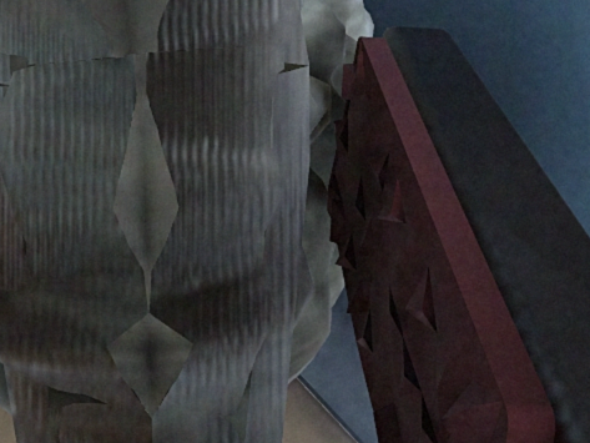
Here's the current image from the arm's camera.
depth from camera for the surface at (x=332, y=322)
about 17.1 centimeters
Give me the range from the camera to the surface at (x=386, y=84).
about 6.2 centimeters
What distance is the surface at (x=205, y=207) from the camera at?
about 4.7 centimeters
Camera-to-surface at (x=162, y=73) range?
about 4.6 centimeters
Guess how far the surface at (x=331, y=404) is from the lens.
about 17.2 centimeters
